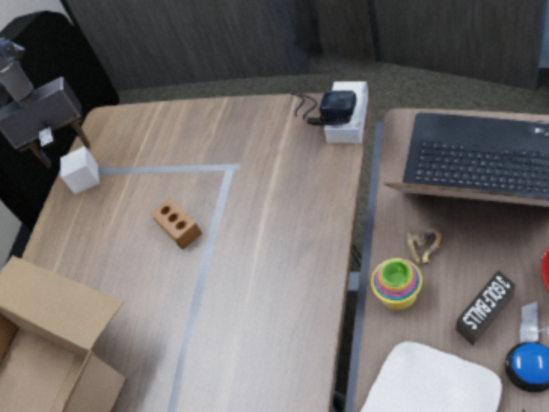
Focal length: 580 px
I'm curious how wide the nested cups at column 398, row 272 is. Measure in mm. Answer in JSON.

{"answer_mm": 82}

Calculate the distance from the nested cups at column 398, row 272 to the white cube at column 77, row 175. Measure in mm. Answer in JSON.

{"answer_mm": 738}

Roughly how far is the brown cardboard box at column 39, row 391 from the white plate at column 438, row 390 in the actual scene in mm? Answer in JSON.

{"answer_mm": 728}

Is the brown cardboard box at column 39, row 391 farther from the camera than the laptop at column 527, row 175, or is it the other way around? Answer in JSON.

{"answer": "laptop"}

